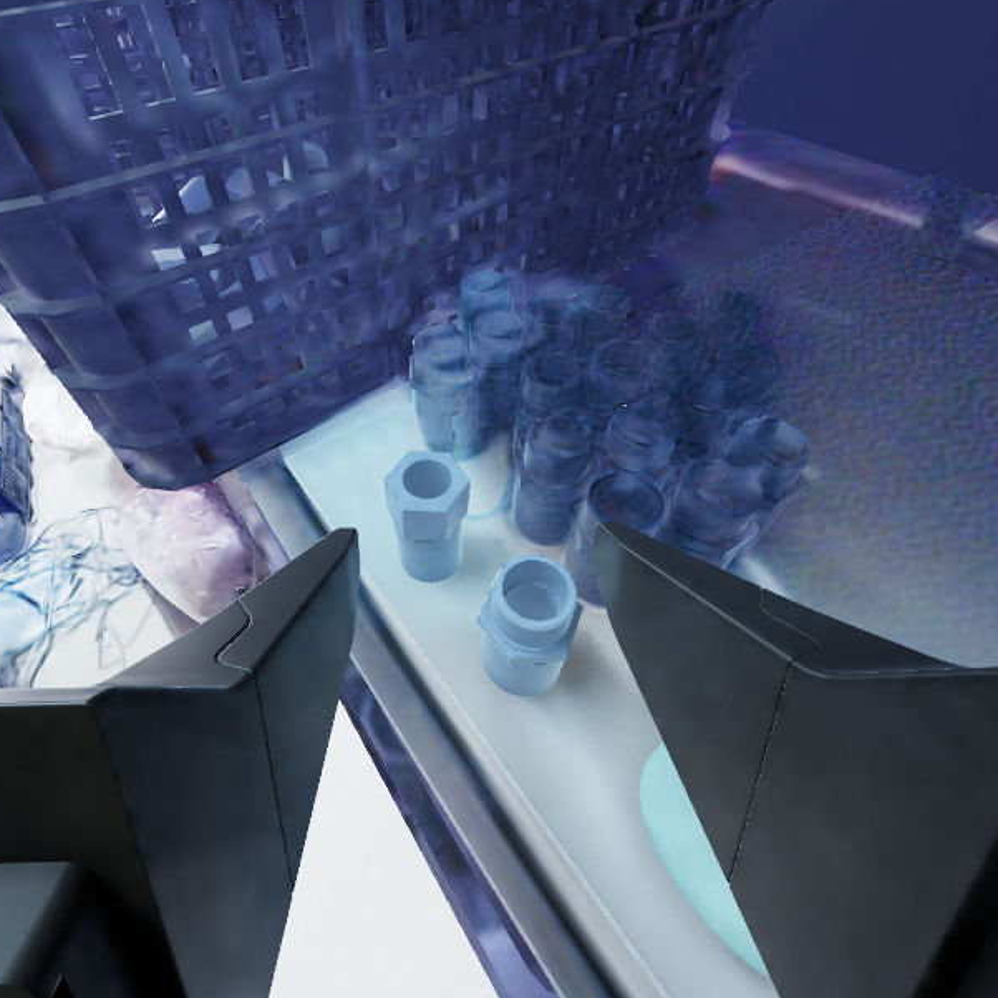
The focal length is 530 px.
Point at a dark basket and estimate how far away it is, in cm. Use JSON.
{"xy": [20, 145], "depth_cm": 16.2}
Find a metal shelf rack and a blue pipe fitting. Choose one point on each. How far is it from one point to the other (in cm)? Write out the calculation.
Metal shelf rack: at (514, 847), depth: about 17.4 cm
Blue pipe fitting: at (541, 595), depth: about 19.3 cm
Gap across the image: about 7.9 cm
Depth gap = 19.3 - 17.4 = 1.9 cm
Distance = sqrt(gap across the image^2 + depth gap^2) = sqrt(7.9^2 + 1.9^2) = 8.1 cm
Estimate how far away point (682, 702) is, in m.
0.078
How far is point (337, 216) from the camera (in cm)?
23.0
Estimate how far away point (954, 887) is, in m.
0.042
